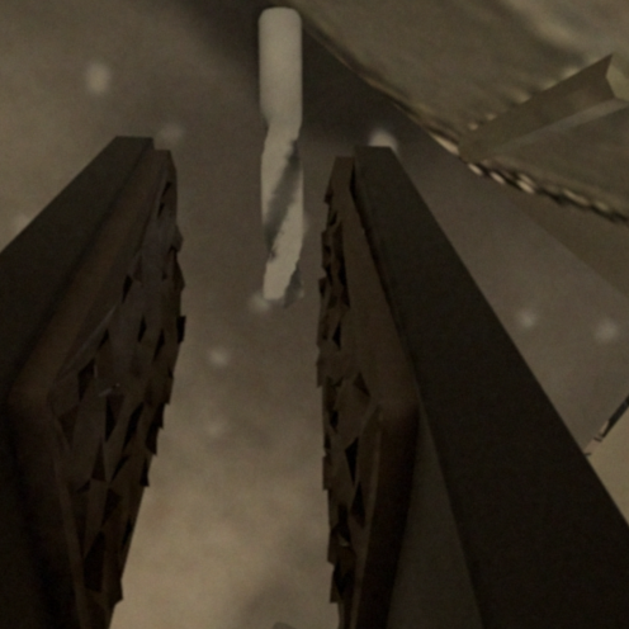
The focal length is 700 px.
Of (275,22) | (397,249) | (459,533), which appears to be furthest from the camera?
(275,22)

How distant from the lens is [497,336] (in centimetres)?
4.2

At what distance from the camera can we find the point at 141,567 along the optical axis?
9.6 centimetres

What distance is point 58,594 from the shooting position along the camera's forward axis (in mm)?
42

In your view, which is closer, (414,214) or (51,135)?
(414,214)

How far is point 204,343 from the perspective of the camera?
0.093 m

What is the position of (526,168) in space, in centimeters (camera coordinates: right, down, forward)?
(2.3, -1.6, 7.8)

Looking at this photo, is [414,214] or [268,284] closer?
[414,214]

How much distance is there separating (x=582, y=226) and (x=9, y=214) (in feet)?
0.234

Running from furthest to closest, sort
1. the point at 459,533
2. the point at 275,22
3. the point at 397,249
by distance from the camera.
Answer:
the point at 275,22 → the point at 397,249 → the point at 459,533

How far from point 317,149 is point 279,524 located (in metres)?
0.052

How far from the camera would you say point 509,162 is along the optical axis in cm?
8.1

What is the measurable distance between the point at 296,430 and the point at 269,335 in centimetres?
1.4

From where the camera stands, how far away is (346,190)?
0.065 meters

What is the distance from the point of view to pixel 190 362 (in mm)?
94

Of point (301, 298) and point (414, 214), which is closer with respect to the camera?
point (414, 214)

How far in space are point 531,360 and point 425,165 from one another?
0.099 ft

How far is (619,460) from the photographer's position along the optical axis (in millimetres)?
89

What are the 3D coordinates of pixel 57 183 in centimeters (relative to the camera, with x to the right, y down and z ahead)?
(-3.3, -1.7, 9.0)

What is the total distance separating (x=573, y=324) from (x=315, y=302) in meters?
0.035

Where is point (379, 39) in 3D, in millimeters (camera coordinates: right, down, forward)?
(7, -29, 75)

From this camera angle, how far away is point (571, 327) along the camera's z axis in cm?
9.6
